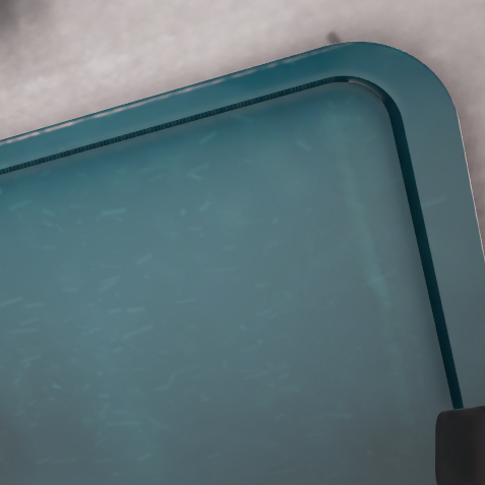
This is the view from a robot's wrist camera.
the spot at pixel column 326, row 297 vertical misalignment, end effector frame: Up: 0.2 centimetres.
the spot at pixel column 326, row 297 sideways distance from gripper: Right: 4.7 centimetres.
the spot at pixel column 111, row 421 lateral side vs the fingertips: Left.
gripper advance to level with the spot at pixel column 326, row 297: 11.3 centimetres.
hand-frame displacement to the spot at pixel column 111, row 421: Left: 1.9 centimetres, down: 4.2 centimetres, forward: 13.7 centimetres.
